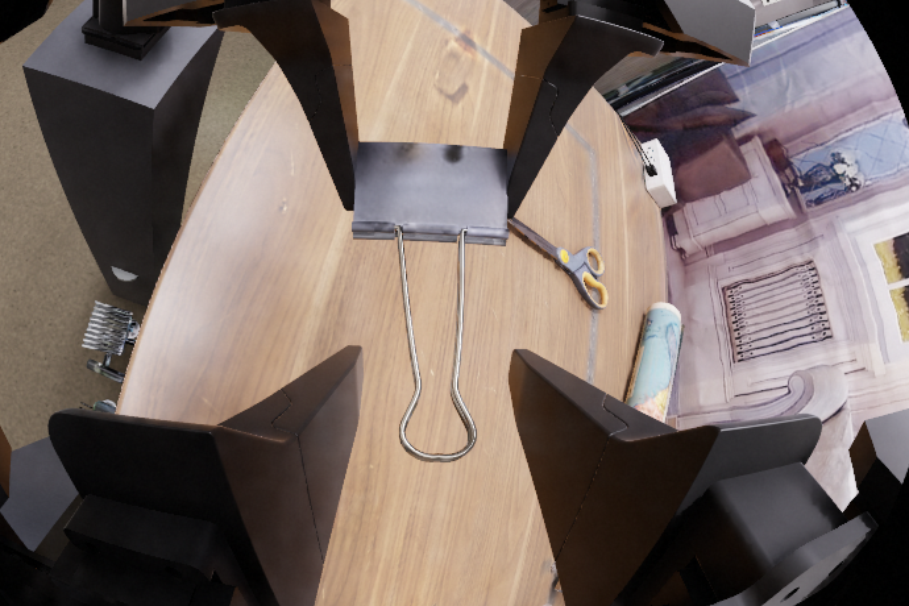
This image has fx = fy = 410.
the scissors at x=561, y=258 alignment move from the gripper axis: right: 7 inches, down: 2 inches
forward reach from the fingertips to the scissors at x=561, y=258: 14 inches
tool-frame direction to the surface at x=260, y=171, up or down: up
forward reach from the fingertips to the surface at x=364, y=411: 6 inches
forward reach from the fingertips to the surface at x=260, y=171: 8 inches
